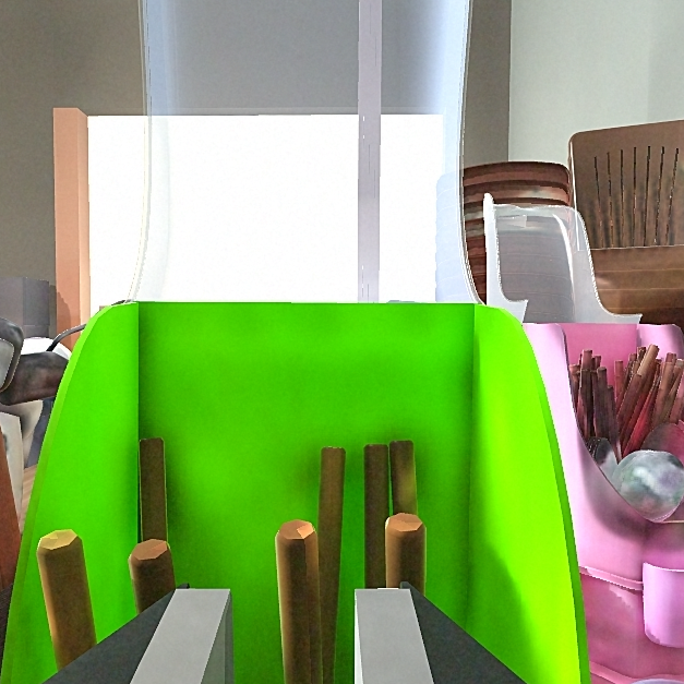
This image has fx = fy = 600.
Which one is farther, camera-wise: point 278,322 or the chopsticks seen at 658,399?
A: the chopsticks seen at 658,399
B: point 278,322
A
What's the range from the camera to point 223,494?
A: 17 centimetres
B: 24 centimetres
A
From where this photo was taken, how far away is point 237,364?
A: 8 centimetres
B: 11 centimetres
C: 17 centimetres
C
Which is nearer to us in this shot, point 217,358 or point 673,661?
A: point 217,358
B: point 673,661
A
how far point 458,328 from point 278,322
A: 5 centimetres
B: 10 centimetres
A
What's the as-the-crow-flies distance from the chopsticks seen at 658,399 to point 170,302?
A: 24 centimetres
B: 44 centimetres
B
What's the camera depth reading for point 170,302?
A: 17 centimetres
B: 8 centimetres
A
